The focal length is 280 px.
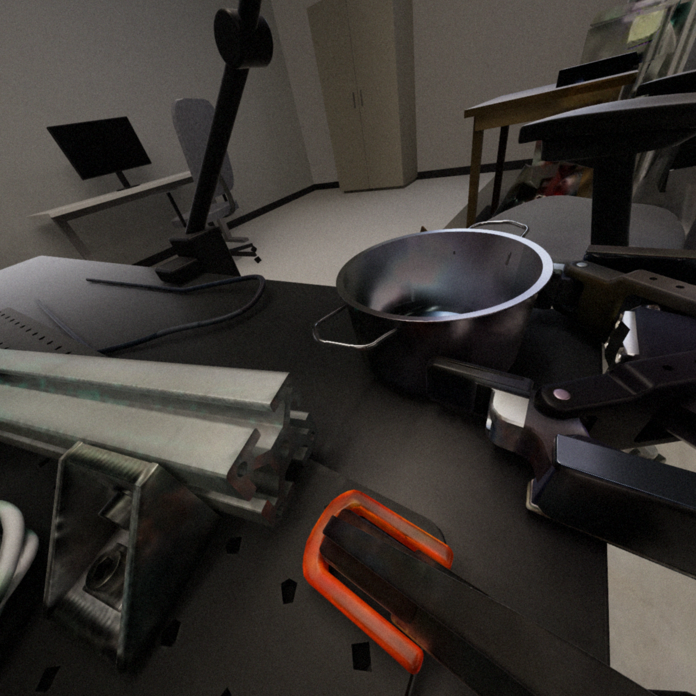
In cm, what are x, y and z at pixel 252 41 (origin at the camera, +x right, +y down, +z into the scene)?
(-8.4, -26.9, 24.9)

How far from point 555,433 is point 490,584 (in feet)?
0.163

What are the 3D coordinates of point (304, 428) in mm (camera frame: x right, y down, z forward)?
(-18, 34, 117)

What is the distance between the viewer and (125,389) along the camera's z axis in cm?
11.6

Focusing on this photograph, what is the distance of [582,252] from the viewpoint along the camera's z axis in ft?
2.149

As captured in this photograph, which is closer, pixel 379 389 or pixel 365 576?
pixel 365 576

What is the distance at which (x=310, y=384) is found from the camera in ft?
0.548

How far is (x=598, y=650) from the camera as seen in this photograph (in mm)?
70

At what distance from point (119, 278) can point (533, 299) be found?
21.40 inches

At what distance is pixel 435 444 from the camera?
4.80 inches

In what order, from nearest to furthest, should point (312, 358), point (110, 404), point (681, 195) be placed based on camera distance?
point (110, 404)
point (312, 358)
point (681, 195)

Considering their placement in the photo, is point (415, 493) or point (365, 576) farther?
point (415, 493)

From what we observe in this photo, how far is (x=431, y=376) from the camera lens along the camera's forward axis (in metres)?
0.115

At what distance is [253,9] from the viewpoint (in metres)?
0.233

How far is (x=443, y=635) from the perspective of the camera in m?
0.063

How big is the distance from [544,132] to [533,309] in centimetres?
40.6

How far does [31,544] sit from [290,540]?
0.091 m

